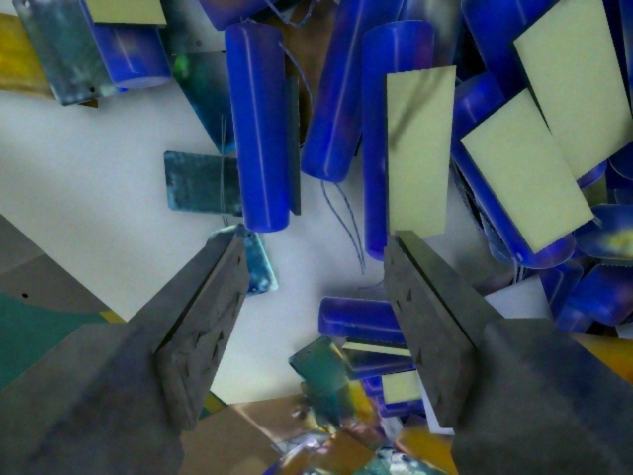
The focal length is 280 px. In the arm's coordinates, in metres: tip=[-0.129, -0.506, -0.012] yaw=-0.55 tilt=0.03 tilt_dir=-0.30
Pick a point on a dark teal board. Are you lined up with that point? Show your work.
Dark teal board: pixel (184, 169)
Going straight down, the gripper lands at: (311, 202)
Gap right in the picture ≈ -0.051 m
Gap up in the picture ≈ 0.016 m
Picture right, in the arm's axes = (cos(yaw), sin(yaw)) = (cos(-0.55), sin(-0.55)) = (0.853, -0.523)
Picture up, in the arm's axes = (-sin(yaw), cos(yaw)) = (0.523, 0.853)
Move = gap right · picture right + gap up · picture up = -0.051 · (0.853, -0.523) + 0.016 · (0.523, 0.853) = (-0.035, 0.040) m
New position = tip + move = (-0.129, -0.506) + (-0.035, 0.040) = (-0.164, -0.466) m
Distance to move = √((-0.035)² + 0.040²) = 0.053 m
Lined up (within 0.02 m)? 0.053 ≥ 0.02, so no
